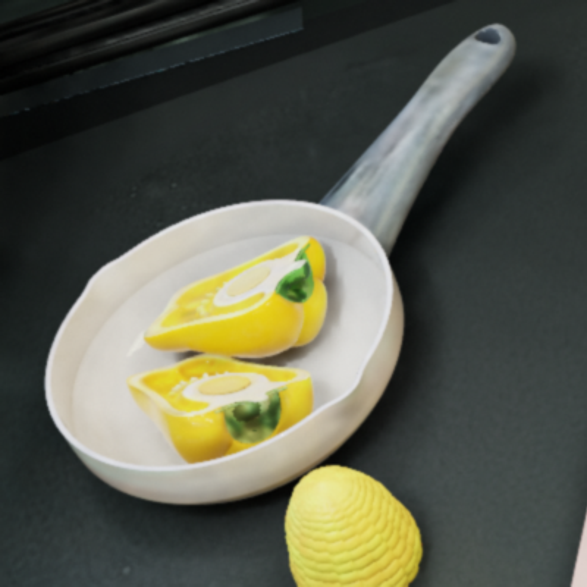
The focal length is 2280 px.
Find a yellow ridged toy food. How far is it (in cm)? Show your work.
Location: (330, 531)
Opposite edges: (284, 526), (416, 526)
Size in pixels = 416 - 284 = 132 px
True size ~ 3.9 cm
Distance from the camera = focal length * true size / size in pixels = 2280 * 3.9 / 132 = 67.4 cm
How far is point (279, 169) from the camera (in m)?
0.816
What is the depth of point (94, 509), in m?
0.722
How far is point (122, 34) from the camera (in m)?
0.894
